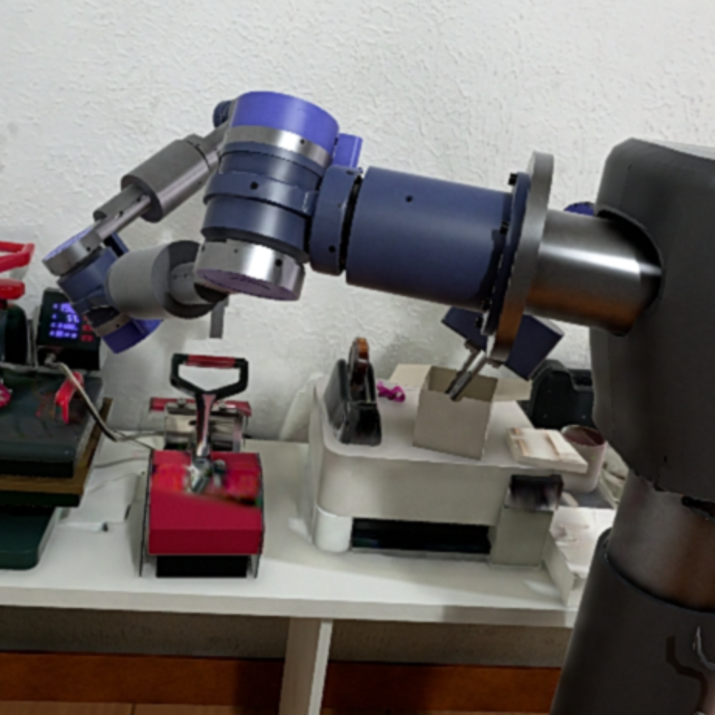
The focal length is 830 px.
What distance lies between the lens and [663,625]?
2.470 feet

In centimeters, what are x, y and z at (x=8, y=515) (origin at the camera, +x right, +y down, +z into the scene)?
(-51.4, 23.3, 121.8)

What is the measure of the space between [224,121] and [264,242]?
0.572 m

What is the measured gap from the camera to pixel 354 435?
126.1 cm

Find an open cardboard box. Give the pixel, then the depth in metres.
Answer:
(442, 417), 1.263 metres

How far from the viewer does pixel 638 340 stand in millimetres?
660

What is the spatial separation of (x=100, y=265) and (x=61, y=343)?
0.455m

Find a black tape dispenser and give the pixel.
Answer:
[359,424]

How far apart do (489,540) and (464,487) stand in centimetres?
11.9

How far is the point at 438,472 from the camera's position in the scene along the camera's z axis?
1261mm

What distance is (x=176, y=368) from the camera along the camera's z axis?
123.6 cm

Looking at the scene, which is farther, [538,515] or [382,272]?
[538,515]

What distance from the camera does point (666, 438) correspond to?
2.192 feet

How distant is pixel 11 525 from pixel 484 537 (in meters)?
0.724

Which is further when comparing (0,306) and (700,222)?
(0,306)

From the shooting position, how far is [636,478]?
771mm

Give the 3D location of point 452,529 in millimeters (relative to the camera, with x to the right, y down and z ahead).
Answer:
(153, 278, 1332)

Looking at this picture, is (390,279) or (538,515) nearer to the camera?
(390,279)

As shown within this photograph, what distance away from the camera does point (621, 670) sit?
2.581 ft
